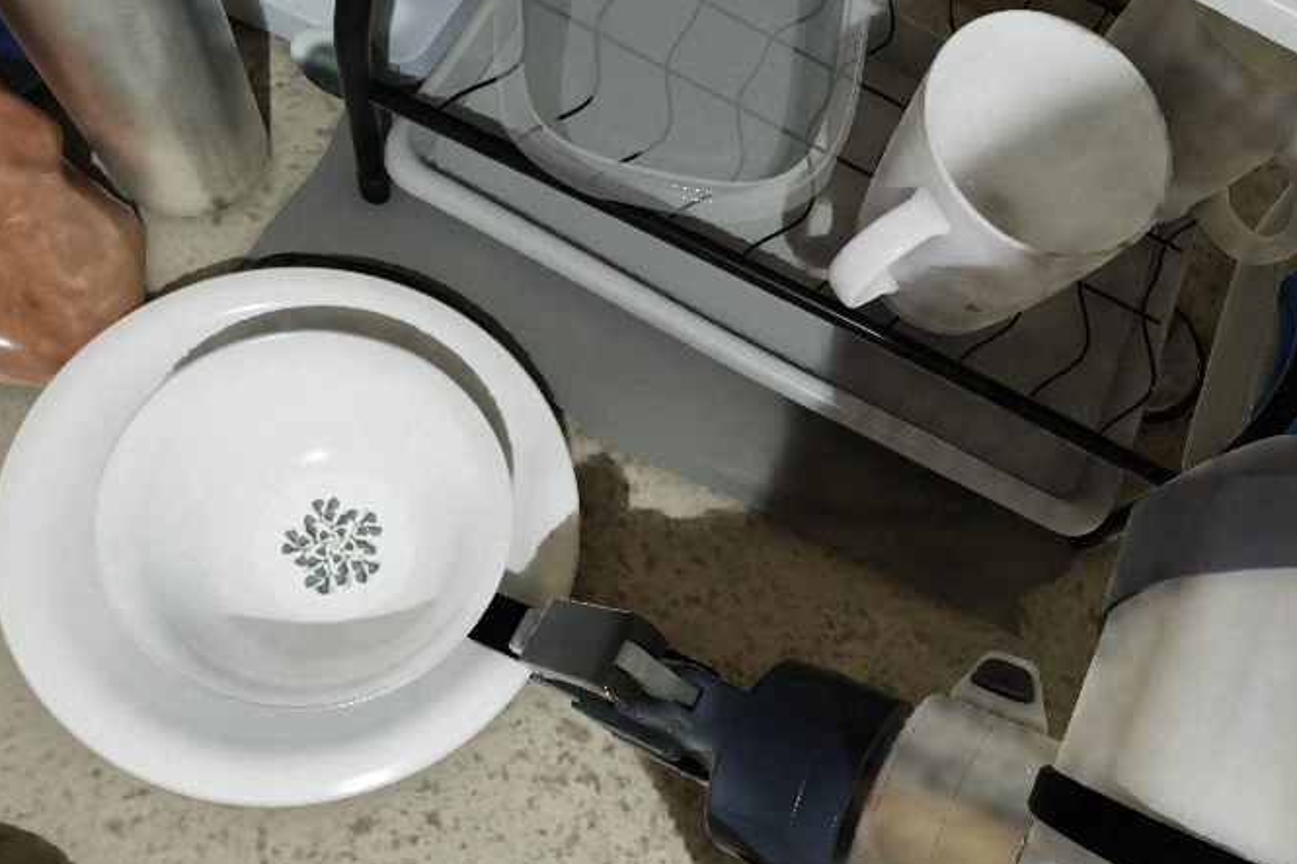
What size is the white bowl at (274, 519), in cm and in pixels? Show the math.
True size ≈ 15.2 cm
Opposite edges: (91, 519), (512, 519)
Apparent size = 512 - 91 = 421 px
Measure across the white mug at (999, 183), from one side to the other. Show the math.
True size ≈ 10.0 cm
Opposite edges: (895, 131), (1127, 247)
Apparent size = √((1127 - 895)² + (247 - 131)²) = 259 px
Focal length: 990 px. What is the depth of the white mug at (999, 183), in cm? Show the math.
Depth = focal length × true size / apparent size = 990 × 10.0 / 259 = 38.2 cm
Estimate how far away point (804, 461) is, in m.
0.493
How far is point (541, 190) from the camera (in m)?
0.476
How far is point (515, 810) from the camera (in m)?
0.438
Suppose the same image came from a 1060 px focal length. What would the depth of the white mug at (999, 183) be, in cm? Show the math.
Depth = focal length × true size / apparent size = 1060 × 10.0 / 259 = 40.9 cm
